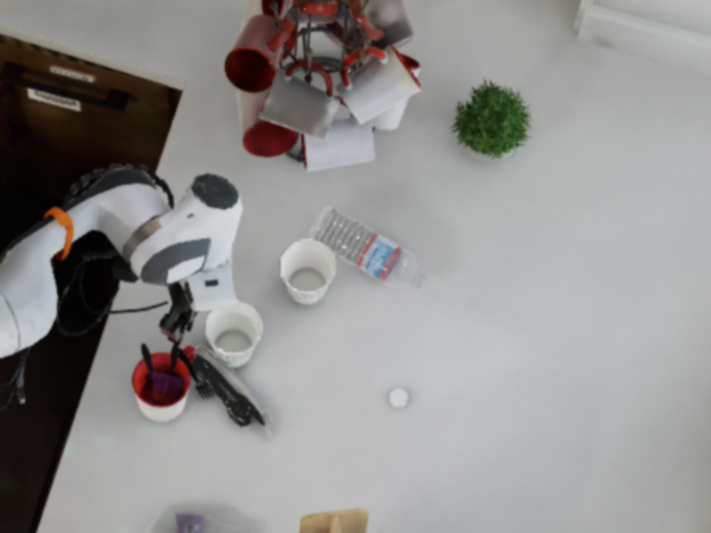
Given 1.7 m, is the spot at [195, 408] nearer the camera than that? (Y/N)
N
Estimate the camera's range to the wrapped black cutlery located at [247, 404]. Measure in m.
Approximately 4.17 m
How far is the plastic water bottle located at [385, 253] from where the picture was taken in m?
Approximately 4.21 m
